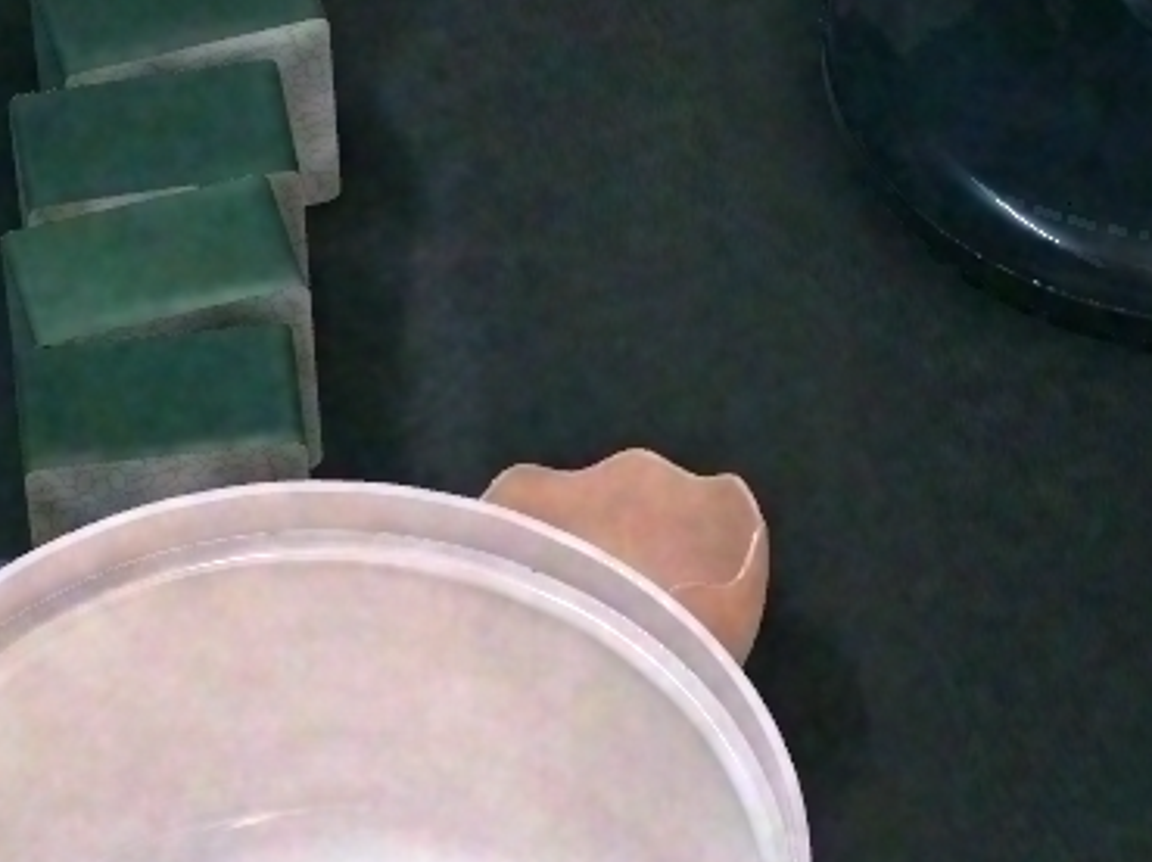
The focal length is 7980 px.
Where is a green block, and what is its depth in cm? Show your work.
Location: (210, 138)
Edge pixels: (18, 201), (298, 169)
Apparent size = √((298 − 18)² + (201 − 169)²) = 282 px
True size ≈ 3.7 cm
Depth = focal length × true size ÷ apparent size = 7980 × 3.7 ÷ 282 = 104.7 cm
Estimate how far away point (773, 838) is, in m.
0.93
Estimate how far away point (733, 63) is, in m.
1.12
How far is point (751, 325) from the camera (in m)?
1.09
